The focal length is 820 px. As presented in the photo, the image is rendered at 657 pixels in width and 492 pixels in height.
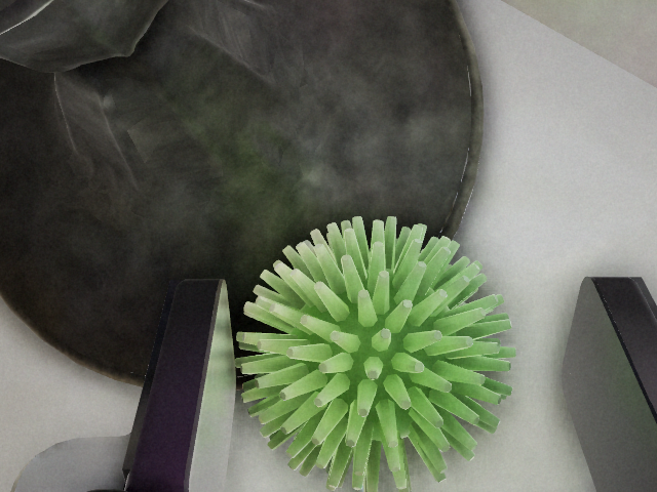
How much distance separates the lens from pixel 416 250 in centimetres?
10.9

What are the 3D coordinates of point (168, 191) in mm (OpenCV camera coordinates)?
(-24, -8, 121)

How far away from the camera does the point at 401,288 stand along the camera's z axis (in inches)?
4.27

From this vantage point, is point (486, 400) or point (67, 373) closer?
point (486, 400)

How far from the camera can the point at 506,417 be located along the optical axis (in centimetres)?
13.5

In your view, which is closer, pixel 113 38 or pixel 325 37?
pixel 113 38

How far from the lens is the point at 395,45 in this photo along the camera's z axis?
0.437ft

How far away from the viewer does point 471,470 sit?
0.134 metres

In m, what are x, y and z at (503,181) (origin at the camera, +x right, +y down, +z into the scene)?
(0.030, -0.011, 0.140)

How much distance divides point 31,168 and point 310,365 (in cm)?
5.9

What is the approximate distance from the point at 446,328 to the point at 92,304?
60 millimetres

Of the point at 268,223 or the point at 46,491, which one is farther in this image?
the point at 268,223

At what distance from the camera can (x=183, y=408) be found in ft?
0.300

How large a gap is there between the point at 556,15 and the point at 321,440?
81 millimetres

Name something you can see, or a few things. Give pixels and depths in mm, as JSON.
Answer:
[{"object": "green spiky ball", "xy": [381, 334], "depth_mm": 100}]

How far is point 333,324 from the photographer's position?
10.8 centimetres

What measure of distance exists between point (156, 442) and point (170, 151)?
43 mm

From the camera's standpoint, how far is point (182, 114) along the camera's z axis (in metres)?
0.105
